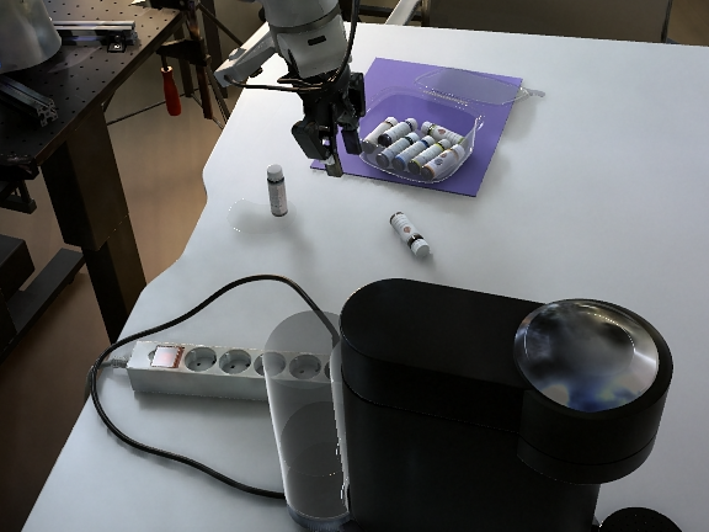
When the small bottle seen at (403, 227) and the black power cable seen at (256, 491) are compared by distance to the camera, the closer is the black power cable.
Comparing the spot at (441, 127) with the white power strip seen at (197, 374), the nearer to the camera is the white power strip seen at (197, 374).
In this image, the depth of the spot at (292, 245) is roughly 141 centimetres.
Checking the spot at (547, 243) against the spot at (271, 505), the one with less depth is the spot at (271, 505).
